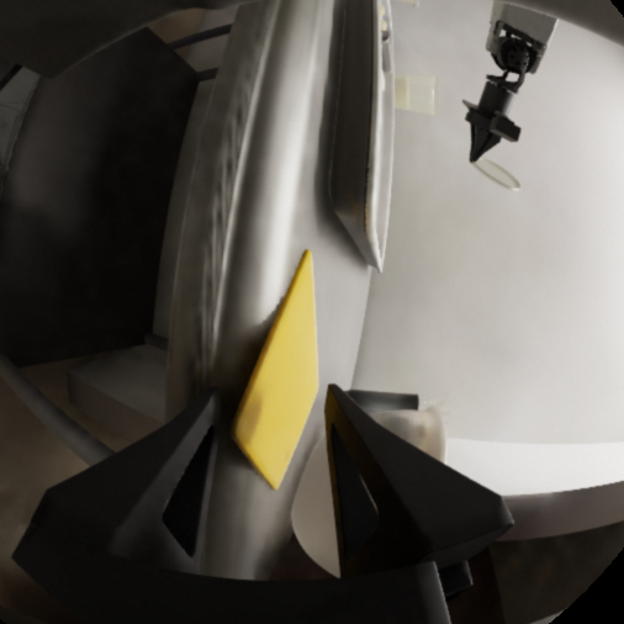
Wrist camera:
What's the along-axis gap between the gripper tips and the baking tray @ <361, 65>? Answer in a sentence. -> Along where the gripper points, the separation between its tips and the baking tray @ <361, 65> is 10.3 cm.
Should you shift left or right to be lined up with the baking tray @ <361, 65>? Answer in a sentence. -> Relative to the end effector, the baking tray @ <361, 65> falls on the right.
In this wrist-cam shot, is pixel <181, 386> on the left or the right side of the fingers? Answer in a sentence. -> In the photo, pixel <181, 386> is found to the left of the gripper.
If the end effector travels 1.8 cm straight along where it's pointed, does it stop short of the thin yellow square @ <292, 381>? -> Yes
Looking at the image, is pixel <243, 53> situated on the gripper's left or right? Answer in a sentence. -> Aligning the TCP with pixel <243, 53> requires a shift to the left.
Does the TCP fall short of pixel <243, 53> after 2 cm along its heading? -> Yes
How far is it from the fingertips to pixel <283, 115>? Answer in a sentence. -> From the end effector fingertips to pixel <283, 115> it is 11.3 cm.
